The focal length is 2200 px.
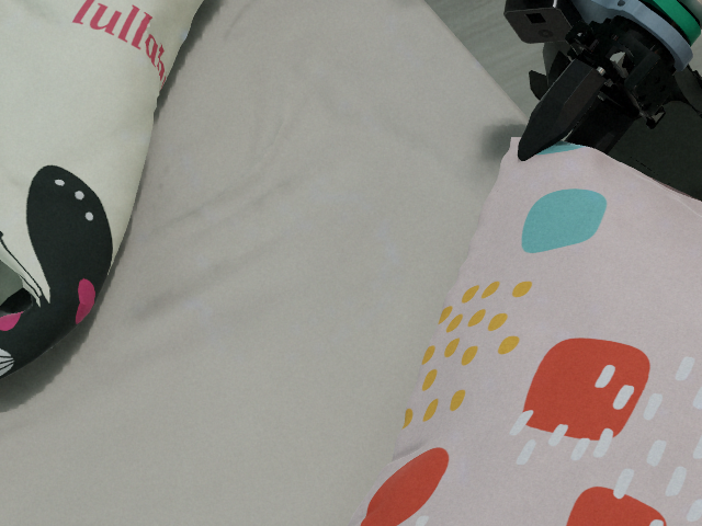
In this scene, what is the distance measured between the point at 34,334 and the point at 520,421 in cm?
36.8

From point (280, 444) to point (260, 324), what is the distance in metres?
0.100

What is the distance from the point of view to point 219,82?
162.0 cm

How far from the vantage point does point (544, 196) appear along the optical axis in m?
1.335

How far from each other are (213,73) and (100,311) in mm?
231

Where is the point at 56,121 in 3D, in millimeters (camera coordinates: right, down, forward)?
(-199, -96, 1489)

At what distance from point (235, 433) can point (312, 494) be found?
0.232 feet

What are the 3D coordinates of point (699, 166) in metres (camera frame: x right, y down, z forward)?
(0.299, -0.083, 1.896)

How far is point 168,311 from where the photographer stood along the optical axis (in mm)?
1483

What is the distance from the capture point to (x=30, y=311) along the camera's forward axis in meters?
1.413

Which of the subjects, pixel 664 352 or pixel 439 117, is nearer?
pixel 664 352

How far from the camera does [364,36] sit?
5.382 ft

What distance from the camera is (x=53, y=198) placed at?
146.8 centimetres

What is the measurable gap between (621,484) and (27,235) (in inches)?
18.72

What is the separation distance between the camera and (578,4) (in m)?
1.455

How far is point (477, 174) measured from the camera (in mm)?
1542

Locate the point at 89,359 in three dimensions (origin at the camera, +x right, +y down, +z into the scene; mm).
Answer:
(-173, 64, 1461)

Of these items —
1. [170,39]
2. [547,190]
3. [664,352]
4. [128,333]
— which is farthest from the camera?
[170,39]

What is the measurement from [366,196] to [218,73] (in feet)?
0.551

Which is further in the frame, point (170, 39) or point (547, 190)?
point (170, 39)

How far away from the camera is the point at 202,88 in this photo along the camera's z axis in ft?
5.305

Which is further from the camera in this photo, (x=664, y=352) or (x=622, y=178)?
(x=622, y=178)

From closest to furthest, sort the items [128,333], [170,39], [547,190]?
[547,190], [128,333], [170,39]
